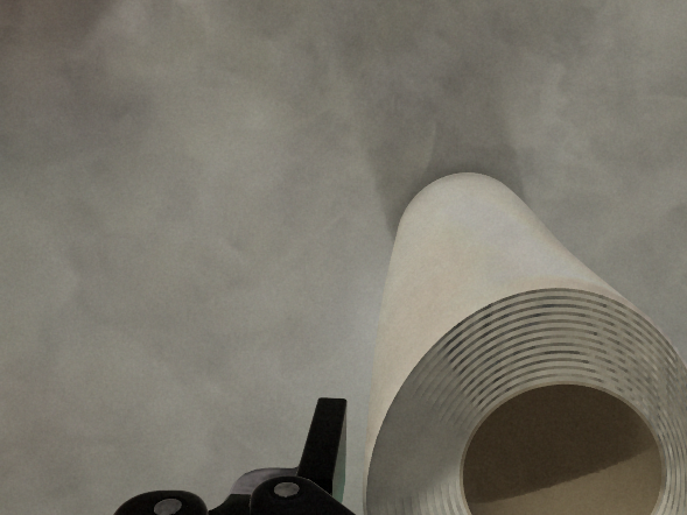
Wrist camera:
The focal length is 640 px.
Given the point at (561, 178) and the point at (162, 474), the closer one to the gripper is the point at (561, 178).
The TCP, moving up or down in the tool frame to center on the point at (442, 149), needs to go 2.4 inches up.
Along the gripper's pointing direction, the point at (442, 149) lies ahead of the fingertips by 9.1 inches.
